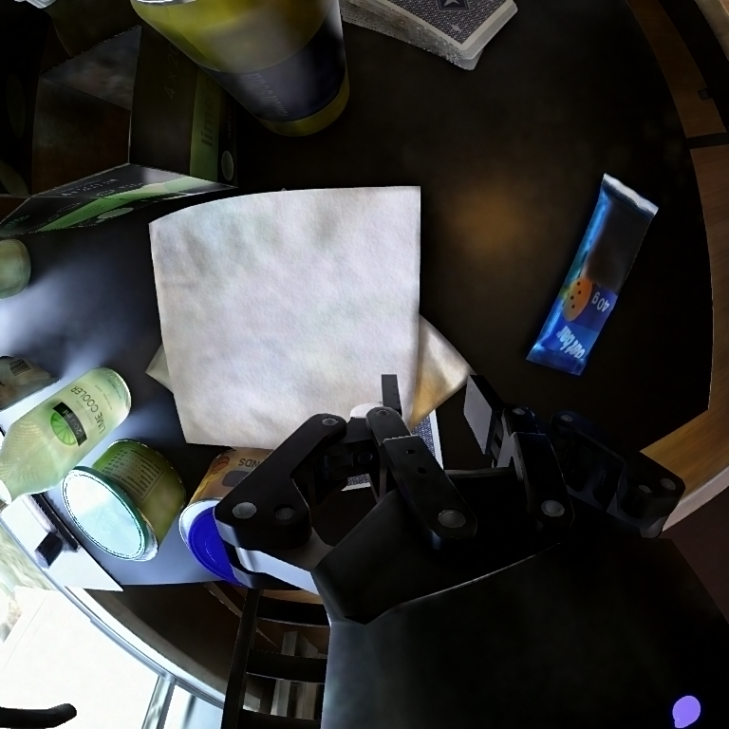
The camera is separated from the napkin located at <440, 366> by 9 in.
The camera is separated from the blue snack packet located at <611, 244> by 7 in.
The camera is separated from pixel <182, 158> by 5 in.
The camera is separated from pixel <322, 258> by 8 in.
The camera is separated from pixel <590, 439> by 4 in.
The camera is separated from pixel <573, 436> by 4 in.
